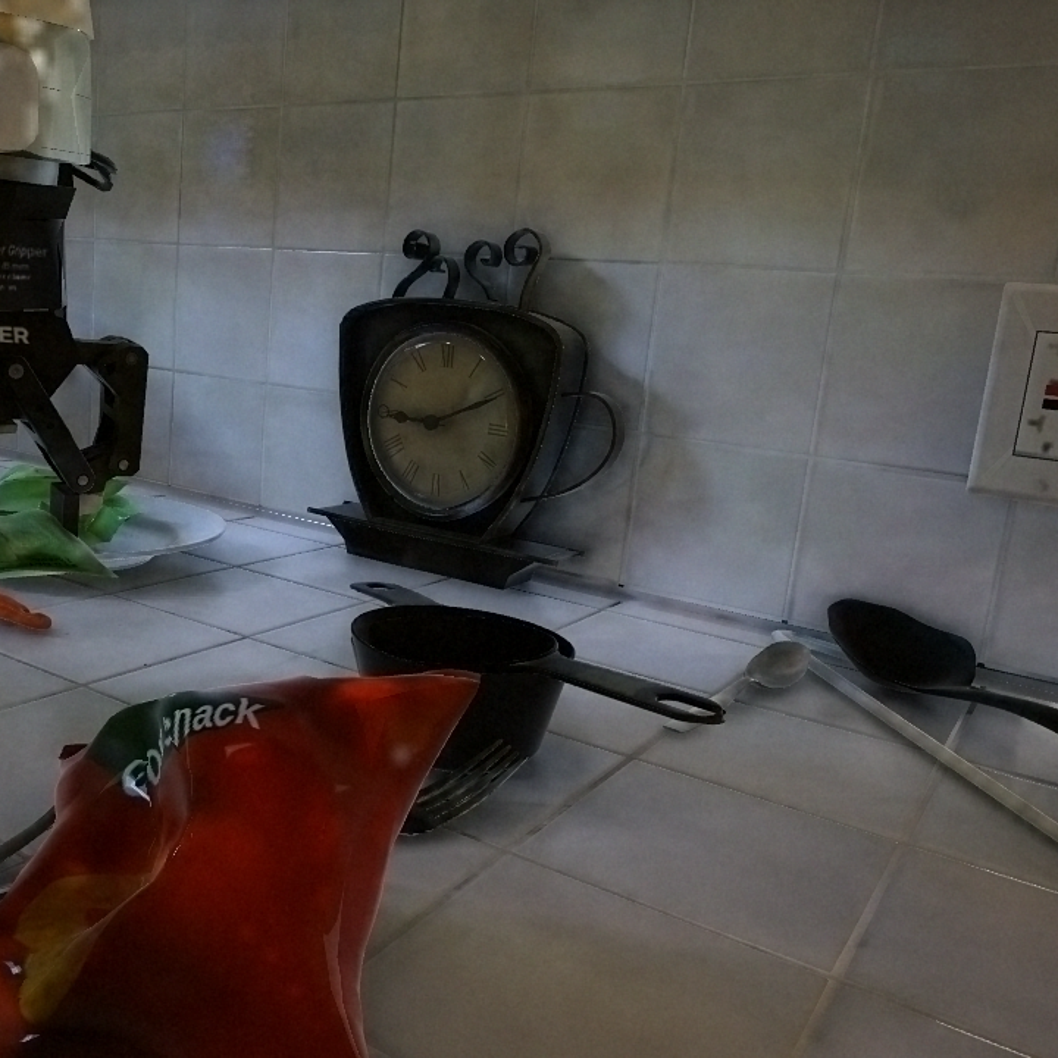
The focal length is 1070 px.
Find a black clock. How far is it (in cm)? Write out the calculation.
Location: (470, 391)
Edges: (447, 577), (507, 238)
Size in pixels = √((507 - 447)² + (577 - 238)²) = 344 px
Actual size ≈ 23.5 cm
Distance = focal length · actual size / size in pixels = 1070 · 23.5 / 344 = 73.1 cm
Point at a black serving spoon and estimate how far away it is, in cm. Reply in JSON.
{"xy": [892, 639], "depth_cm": 62.1}
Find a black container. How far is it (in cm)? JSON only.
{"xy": [432, 632], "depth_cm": 49.5}
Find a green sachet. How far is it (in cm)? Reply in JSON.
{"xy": [18, 551], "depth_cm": 44.0}
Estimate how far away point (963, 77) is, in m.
0.589
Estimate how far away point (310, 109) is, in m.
0.842
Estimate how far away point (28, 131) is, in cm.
38.2
